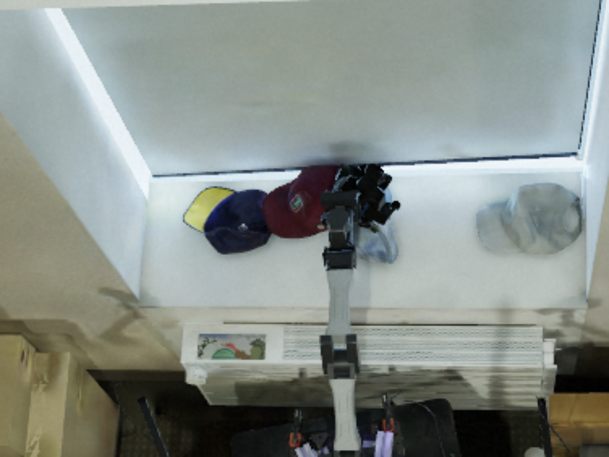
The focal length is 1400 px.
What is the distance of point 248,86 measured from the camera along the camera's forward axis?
3500 millimetres

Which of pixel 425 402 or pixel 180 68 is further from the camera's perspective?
pixel 425 402

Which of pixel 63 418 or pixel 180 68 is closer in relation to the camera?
pixel 180 68

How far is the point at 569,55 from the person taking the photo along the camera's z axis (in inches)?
132.15

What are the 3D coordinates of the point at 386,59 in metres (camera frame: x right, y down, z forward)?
(0.195, -0.405, 3.370)

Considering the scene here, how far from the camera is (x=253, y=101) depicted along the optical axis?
357.2 centimetres

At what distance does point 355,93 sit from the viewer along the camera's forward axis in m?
3.531

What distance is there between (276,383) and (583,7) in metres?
1.541

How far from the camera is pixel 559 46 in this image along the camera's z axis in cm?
331.4

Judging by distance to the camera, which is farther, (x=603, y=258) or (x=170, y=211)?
(x=170, y=211)

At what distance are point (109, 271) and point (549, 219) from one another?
118.7cm

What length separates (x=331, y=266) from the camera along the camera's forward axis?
349.8 cm

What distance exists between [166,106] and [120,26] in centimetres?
40.1

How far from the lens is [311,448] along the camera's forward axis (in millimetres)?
3714

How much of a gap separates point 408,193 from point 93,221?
3.076 feet

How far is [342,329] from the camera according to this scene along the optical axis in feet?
11.172

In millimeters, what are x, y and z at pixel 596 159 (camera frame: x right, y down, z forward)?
(698, -164, 3369)
